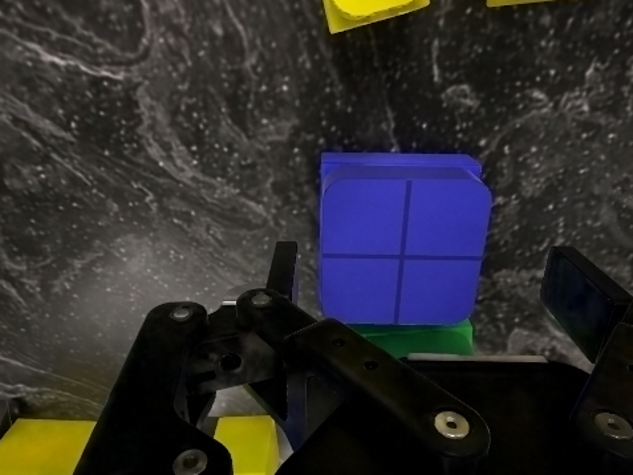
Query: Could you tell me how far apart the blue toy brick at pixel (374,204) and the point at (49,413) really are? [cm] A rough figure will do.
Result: I get 22 cm.
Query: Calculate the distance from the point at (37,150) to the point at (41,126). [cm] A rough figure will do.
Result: 1 cm or so.
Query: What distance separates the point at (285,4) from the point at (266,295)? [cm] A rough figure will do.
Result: roughly 12 cm
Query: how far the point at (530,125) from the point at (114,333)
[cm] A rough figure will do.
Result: I get 22 cm.
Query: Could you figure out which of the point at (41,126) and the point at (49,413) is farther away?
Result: The point at (49,413).
